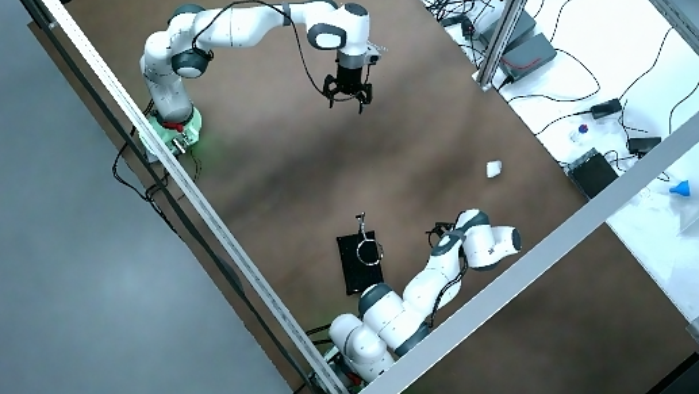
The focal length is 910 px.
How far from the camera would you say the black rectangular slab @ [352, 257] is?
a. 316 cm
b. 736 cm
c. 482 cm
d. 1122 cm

a.

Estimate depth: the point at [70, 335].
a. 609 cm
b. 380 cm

b.

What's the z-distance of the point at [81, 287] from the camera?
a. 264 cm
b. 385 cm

b.

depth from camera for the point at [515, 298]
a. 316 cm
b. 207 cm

a.

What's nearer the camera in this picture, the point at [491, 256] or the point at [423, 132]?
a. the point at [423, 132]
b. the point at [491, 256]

b.

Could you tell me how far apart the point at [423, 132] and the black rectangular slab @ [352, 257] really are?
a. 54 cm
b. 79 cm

a.

